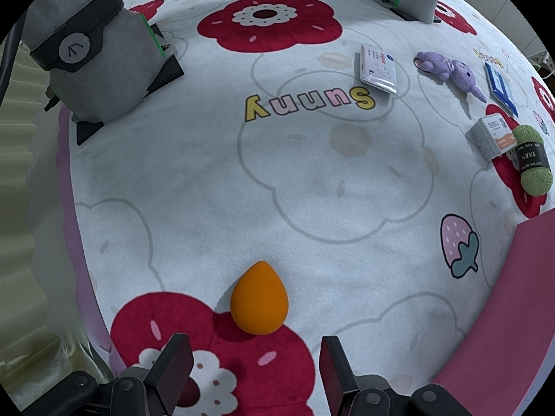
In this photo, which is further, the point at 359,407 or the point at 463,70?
the point at 463,70

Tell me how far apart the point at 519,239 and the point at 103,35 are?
542 mm

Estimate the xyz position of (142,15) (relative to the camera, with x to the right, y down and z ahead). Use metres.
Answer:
(-0.153, -0.225, 0.151)

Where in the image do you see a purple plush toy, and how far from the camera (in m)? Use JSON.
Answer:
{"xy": [438, 62], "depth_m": 0.222}

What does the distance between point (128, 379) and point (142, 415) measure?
1.7cm

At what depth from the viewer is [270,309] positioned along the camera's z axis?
12.7 cm

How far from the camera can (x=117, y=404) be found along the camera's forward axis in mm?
33

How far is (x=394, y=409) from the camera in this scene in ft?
0.136

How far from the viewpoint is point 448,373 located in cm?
12.9

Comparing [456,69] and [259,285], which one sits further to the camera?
[456,69]

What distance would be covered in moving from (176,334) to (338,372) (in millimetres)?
72

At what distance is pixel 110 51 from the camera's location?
141mm

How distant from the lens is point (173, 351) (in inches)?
2.76

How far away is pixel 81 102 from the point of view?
6.61 inches

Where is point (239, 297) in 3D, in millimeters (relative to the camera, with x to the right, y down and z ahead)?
(-24, 58, 133)

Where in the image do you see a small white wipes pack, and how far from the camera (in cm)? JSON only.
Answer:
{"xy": [373, 75], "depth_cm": 20.7}

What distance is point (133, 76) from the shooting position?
7.26 inches

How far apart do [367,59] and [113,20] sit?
292 mm

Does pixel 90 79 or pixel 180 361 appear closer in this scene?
pixel 180 361

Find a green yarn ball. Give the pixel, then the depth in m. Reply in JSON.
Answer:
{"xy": [513, 148], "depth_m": 0.205}

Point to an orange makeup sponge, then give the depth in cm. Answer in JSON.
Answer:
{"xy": [251, 308], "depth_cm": 12.6}
